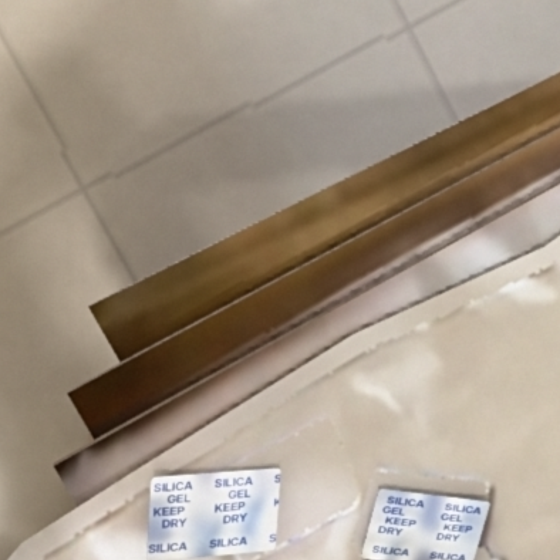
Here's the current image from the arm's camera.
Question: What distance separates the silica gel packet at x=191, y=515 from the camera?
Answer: 36.2 centimetres

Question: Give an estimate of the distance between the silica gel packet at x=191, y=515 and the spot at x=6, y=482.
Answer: 54.1 centimetres

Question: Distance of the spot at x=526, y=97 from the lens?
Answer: 40.9 centimetres

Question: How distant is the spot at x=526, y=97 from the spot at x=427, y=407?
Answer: 12.3 centimetres

